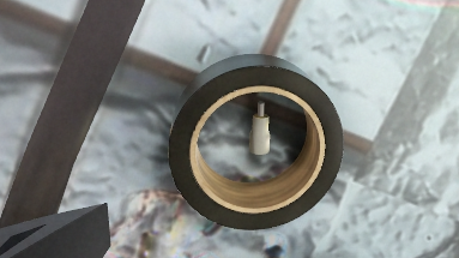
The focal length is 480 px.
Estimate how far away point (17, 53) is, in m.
0.15
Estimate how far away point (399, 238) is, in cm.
19.9
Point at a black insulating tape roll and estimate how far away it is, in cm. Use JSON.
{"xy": [293, 196], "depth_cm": 16.2}
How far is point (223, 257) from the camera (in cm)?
18.6
